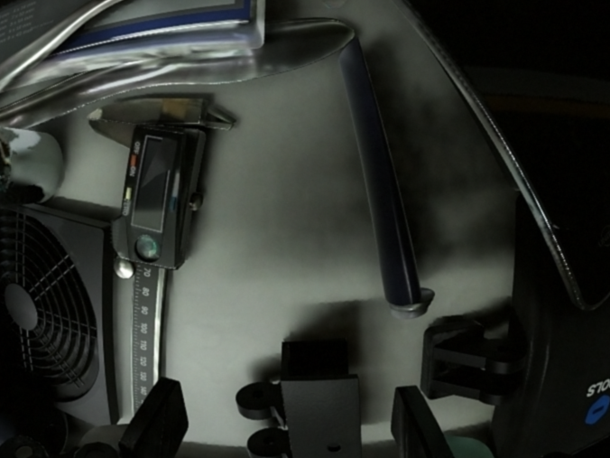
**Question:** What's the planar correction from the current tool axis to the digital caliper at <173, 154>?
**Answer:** left: 5.0 centimetres and up: 8.4 centimetres

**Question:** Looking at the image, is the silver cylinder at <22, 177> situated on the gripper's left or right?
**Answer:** left

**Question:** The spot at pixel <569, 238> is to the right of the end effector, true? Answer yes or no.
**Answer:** yes

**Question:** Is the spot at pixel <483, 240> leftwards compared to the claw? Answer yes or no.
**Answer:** no

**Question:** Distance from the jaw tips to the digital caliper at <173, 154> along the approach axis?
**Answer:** 3.7 centimetres

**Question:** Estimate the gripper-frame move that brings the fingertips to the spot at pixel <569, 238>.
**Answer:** right: 11.9 centimetres, up: 5.0 centimetres and forward: 2.0 centimetres

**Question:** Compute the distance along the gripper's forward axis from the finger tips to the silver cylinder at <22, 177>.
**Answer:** 1.8 centimetres

